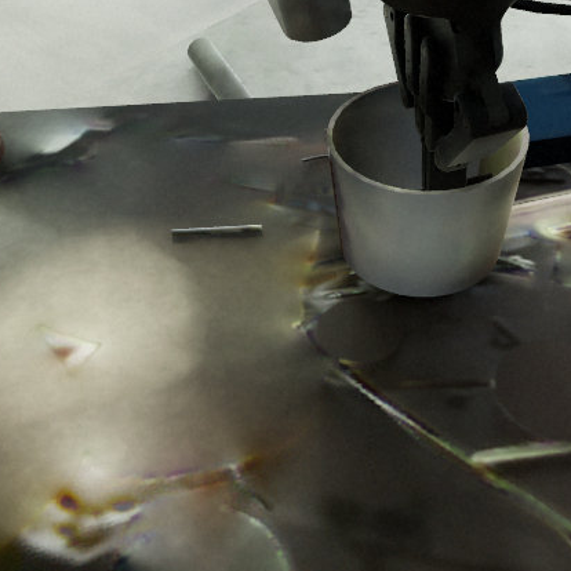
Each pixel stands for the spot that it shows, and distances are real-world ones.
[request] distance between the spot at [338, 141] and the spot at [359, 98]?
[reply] roughly 29 millimeters
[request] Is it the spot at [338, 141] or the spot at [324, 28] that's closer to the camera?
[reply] The closer one is the spot at [324, 28].
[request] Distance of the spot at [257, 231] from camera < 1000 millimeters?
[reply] Yes.
